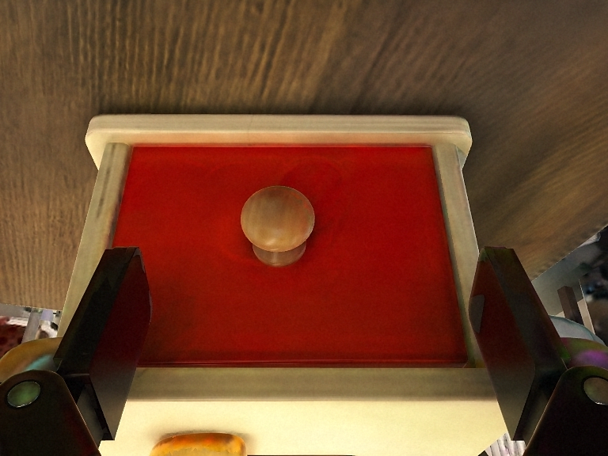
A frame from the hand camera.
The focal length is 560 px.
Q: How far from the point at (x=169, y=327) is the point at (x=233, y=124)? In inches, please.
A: I'd say 3.1 in.
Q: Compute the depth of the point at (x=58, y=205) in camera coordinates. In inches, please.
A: That's 10.4 in.
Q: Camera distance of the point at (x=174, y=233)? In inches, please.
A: The point at (x=174, y=233) sits about 7.5 in away.
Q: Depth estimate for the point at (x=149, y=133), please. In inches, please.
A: About 8.1 in from the camera.
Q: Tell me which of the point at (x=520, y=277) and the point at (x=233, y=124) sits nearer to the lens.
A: That's the point at (x=520, y=277).
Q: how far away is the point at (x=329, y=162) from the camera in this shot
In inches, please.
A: Roughly 8.2 in.
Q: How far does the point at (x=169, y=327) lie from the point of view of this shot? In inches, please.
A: Roughly 6.7 in.
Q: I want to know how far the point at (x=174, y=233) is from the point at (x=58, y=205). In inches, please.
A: Best guess: 4.1 in.
